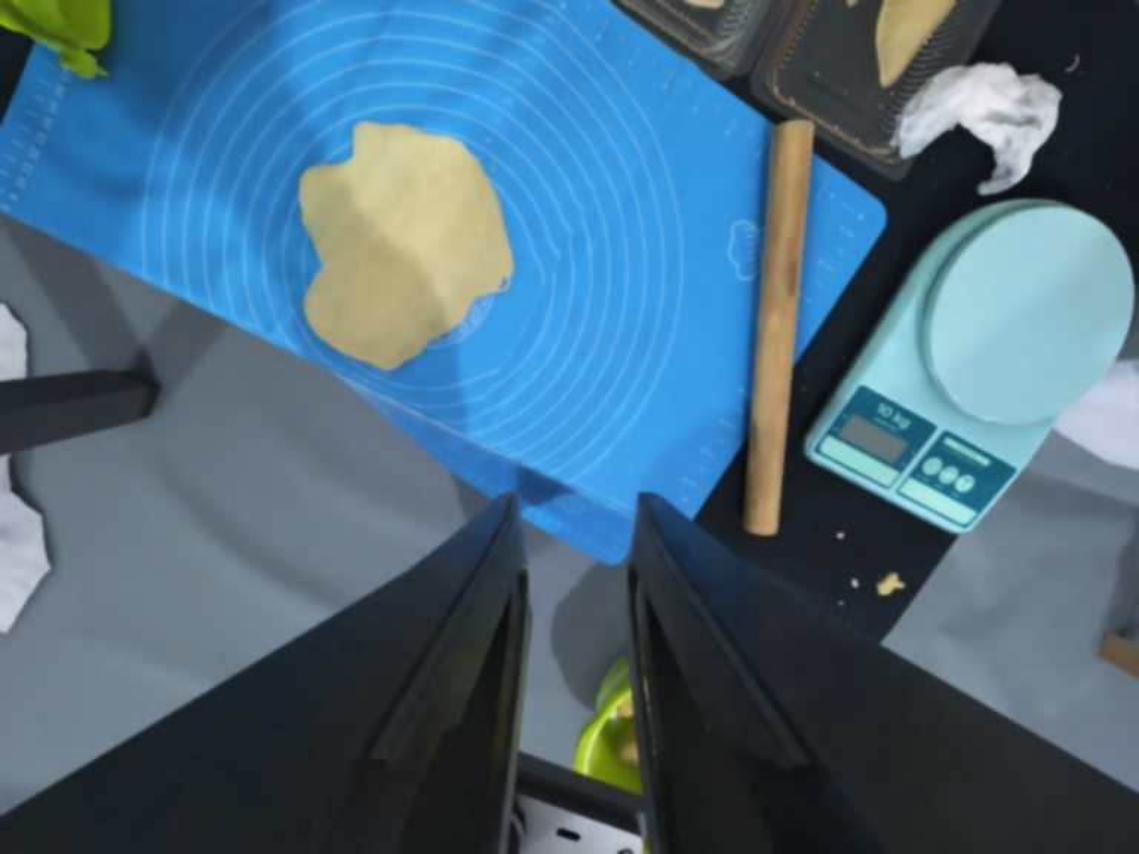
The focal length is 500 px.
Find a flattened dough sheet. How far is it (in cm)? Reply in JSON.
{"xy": [432, 243], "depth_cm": 33.1}
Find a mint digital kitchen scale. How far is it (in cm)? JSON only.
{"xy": [905, 404], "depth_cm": 35.7}
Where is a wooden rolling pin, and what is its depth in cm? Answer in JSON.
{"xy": [763, 497], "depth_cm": 36.2}
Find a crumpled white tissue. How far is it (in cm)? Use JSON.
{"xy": [995, 111], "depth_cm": 32.4}
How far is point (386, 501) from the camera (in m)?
0.586
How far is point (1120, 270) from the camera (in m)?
0.335
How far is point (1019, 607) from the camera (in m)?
0.691
